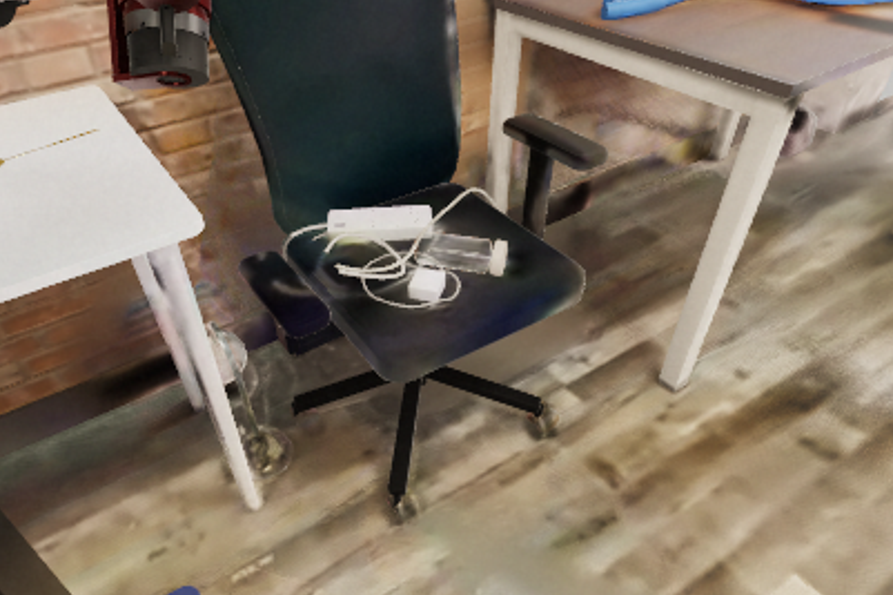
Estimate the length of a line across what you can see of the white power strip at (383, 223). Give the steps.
Physical size: about 21.1 cm
Edge pixels: (327, 225), (429, 222)
Size in the image = sqrt((429 - 327)^2 + (225 - 222)^2) = 102 px
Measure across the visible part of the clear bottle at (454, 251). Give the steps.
Physical size: about 14.7 cm
Edge pixels: (414, 246), (491, 256)
Size in the image = sqrt((491 - 414)^2 + (256 - 246)^2) = 78 px
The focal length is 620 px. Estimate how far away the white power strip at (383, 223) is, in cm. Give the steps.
Distance from the camera = focal length * physical size / size in the image = 620 * 21.1 / 102 = 128.3 cm
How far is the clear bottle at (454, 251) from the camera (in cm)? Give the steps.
Distance from the camera = focal length * physical size / size in the image = 620 * 14.7 / 78 = 116.8 cm
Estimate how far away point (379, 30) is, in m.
1.25
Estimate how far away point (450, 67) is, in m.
1.31
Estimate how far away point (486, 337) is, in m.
1.10
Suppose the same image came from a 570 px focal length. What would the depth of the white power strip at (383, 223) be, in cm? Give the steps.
Distance from the camera = focal length * physical size / size in the image = 570 * 21.1 / 102 = 117.9 cm
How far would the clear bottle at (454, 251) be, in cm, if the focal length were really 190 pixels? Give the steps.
Distance from the camera = focal length * physical size / size in the image = 190 * 14.7 / 78 = 35.8 cm
